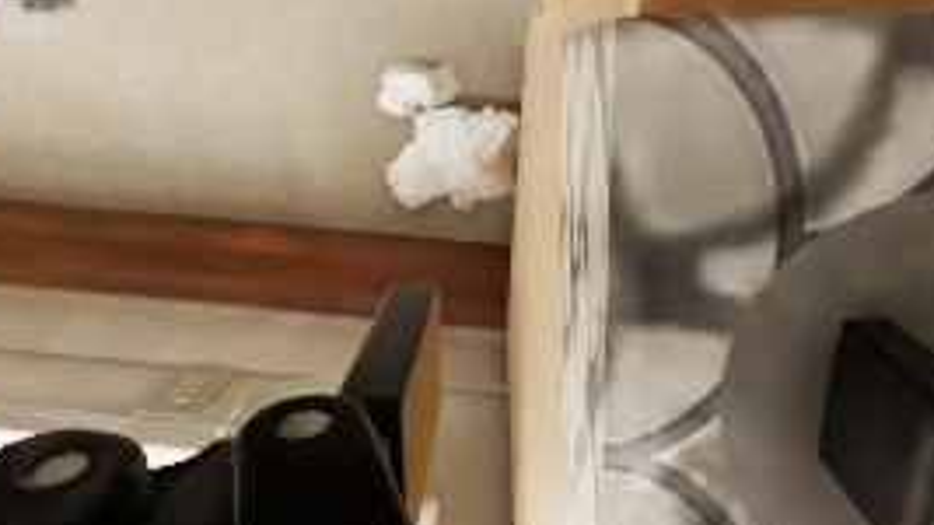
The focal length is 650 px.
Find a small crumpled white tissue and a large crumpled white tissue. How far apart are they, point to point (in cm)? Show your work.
Small crumpled white tissue: pixel (400, 78), depth ≈ 88.1 cm
Large crumpled white tissue: pixel (487, 162), depth ≈ 90.1 cm
Difference in the image plane ≈ 16.3 cm
Depth difference = 90.1 − 88.1 = 2.0 cm
Straight-line distance = √(difference in the image plane² + depth difference²) = √(16.3² + 2.0²) = 16.4 cm
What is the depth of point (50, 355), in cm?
87.9
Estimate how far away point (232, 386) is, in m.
0.842
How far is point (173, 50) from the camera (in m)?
0.933
